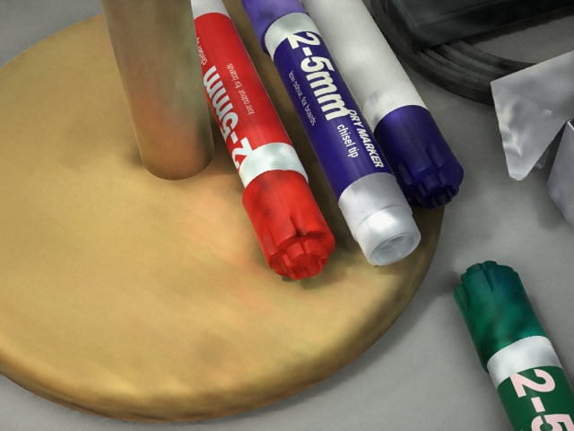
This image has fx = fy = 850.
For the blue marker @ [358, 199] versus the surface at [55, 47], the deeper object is the surface at [55, 47].
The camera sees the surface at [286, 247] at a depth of twenty-three centimetres.
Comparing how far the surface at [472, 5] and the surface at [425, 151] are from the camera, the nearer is the surface at [425, 151].
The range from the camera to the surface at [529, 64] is thirty centimetres.
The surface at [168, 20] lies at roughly twenty-two centimetres from the camera.
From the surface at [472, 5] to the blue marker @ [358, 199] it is ten centimetres.
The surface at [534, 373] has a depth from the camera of twenty-two centimetres.
